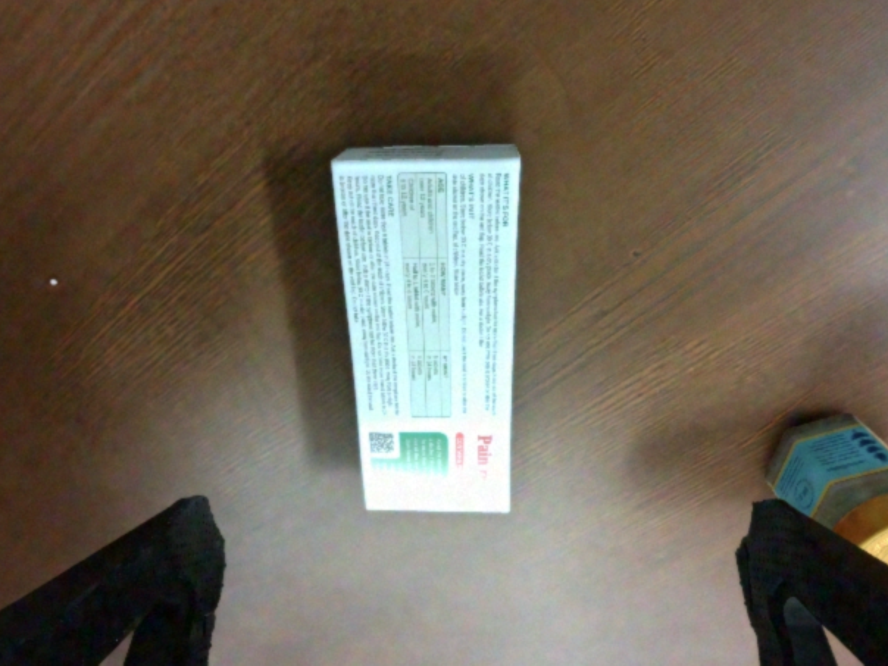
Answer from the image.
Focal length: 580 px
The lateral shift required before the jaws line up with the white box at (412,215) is 0.019m to the left.
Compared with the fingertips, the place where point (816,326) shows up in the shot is higher.
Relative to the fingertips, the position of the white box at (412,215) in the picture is higher.
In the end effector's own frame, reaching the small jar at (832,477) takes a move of 0.115m to the right, 0.061m down and 0.081m forward.
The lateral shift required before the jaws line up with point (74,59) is 0.120m to the left.
